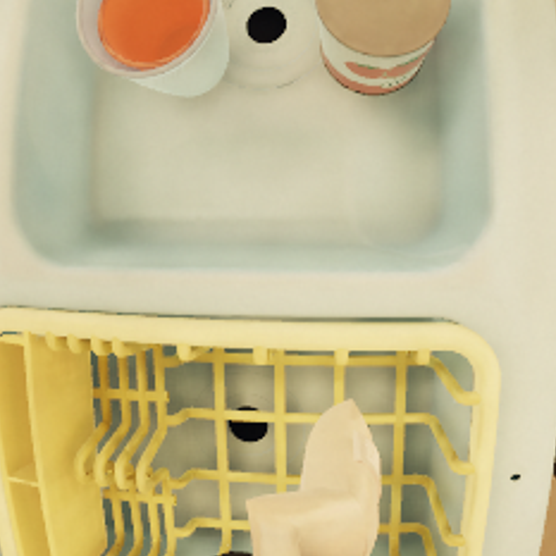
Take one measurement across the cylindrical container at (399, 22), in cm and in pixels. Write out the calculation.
Physical span ≈ 4.3 cm
Edges: (317, 14), (448, 14)
Span in pixels = 448 - 317 = 131 px
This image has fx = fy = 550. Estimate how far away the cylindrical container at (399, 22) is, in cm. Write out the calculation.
Depth = focal length · physical span / span in pixels = 550 · 4.3 / 131 = 18.1 cm
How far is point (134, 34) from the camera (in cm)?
20.2
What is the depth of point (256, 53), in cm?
23.4
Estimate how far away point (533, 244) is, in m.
0.171
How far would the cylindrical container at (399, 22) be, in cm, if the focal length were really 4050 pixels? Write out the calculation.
Depth = focal length · physical span / span in pixels = 4050 · 4.3 / 131 = 132.9 cm
